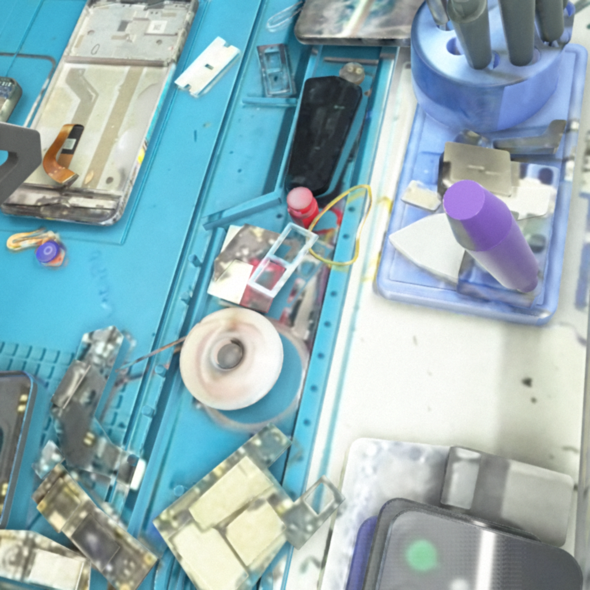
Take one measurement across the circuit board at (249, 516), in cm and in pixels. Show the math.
True span: about 4.3 cm
Opposite edges: (211, 471), (278, 552)
Span in the image = sqrt((278 - 211)^2 + (552 - 471)^2) = 105 px
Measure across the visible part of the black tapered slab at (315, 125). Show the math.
True span: about 2.9 cm
Opposite edges: (296, 122), (349, 132)
Span in the image = sqrt((349 - 296)^2 + (132 - 122)^2) = 54 px
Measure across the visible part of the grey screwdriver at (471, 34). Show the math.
True span: about 1.5 cm
Opposite edges: (456, 35), (490, 33)
Span in the image = sqrt((490 - 456)^2 + (35 - 33)^2) = 34 px
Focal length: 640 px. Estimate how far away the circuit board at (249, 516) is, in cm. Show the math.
Distance = focal length * true span / span in the image = 640 * 4.3 / 105 = 26.2 cm
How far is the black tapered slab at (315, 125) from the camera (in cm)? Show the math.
Distance = focal length * true span / span in the image = 640 * 2.9 / 54 = 34.4 cm
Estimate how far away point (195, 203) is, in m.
0.34
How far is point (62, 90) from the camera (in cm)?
38.8
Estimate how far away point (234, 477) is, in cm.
26.4
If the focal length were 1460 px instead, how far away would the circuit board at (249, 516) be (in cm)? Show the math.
Distance = focal length * true span / span in the image = 1460 * 4.3 / 105 = 59.8 cm
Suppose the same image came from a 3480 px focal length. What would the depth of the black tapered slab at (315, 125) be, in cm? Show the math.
Distance = focal length * true span / span in the image = 3480 * 2.9 / 54 = 186.9 cm
